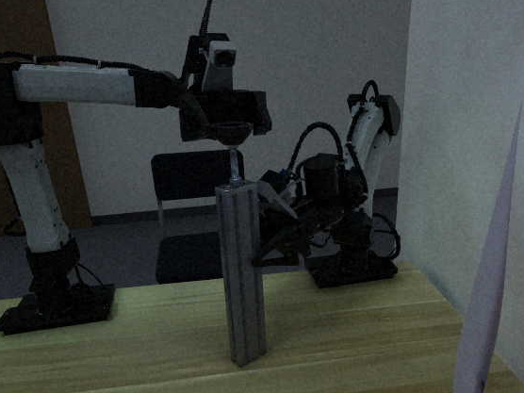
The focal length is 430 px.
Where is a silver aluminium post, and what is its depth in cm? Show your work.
Location: (247, 232)
Edge pixels: (223, 275), (261, 272)
Apparent size = √((261 − 223)² + (275 − 272)²) = 38 px
Real size ≈ 6.2 cm
Distance from the camera = focal length × real size ÷ apparent size = 430 × 6.2 ÷ 38 = 70.2 cm
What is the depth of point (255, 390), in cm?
67.7
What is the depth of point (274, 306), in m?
0.901
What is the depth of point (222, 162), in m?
1.949
